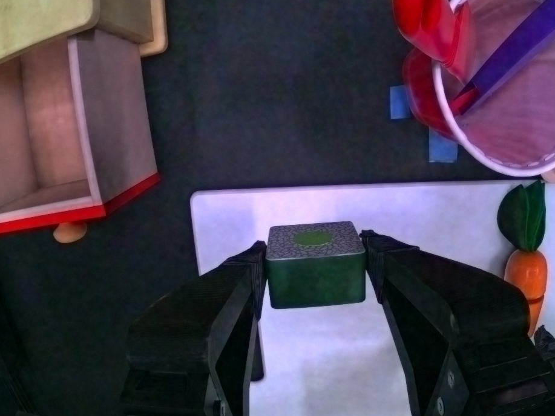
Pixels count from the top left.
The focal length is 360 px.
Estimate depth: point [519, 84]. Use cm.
19.0 cm

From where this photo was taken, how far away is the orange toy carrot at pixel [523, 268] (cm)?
23.7 cm

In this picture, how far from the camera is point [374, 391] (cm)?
30.9 cm

